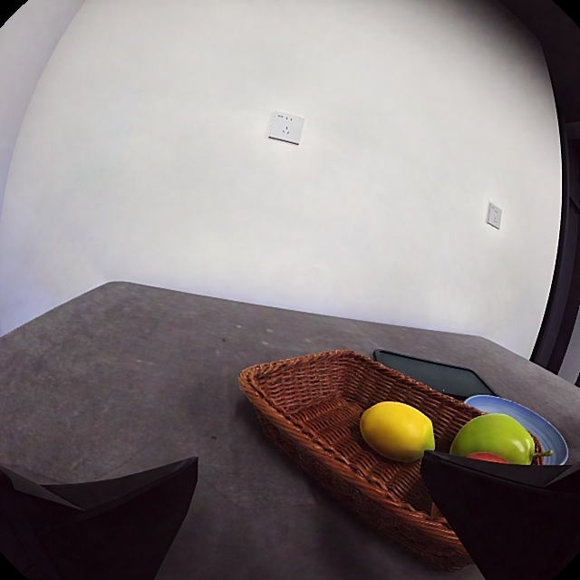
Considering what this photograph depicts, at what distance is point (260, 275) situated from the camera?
2.398ft

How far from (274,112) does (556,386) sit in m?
1.145

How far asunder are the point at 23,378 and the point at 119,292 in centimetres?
39.8

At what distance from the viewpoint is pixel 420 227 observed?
79.4cm

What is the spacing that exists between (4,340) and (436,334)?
1.092m

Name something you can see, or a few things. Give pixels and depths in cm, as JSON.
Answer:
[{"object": "yellow lemon", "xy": [394, 424], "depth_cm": 20.4}]

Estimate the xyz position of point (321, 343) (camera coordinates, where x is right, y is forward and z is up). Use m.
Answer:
(0.064, 0.544, -0.111)

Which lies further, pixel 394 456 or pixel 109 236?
pixel 109 236

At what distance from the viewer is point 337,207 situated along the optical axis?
2.401 feet

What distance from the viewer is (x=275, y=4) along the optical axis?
54.3 cm

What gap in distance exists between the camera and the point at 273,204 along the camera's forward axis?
698mm

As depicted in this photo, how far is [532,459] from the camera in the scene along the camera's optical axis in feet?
0.460

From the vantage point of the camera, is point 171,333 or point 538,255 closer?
point 171,333

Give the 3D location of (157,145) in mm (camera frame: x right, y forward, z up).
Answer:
(-364, 602, 396)

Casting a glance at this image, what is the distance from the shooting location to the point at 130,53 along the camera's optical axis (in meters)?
0.503

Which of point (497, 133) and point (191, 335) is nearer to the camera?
point (191, 335)

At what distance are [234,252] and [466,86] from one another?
1156mm

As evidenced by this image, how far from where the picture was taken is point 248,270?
72.2cm
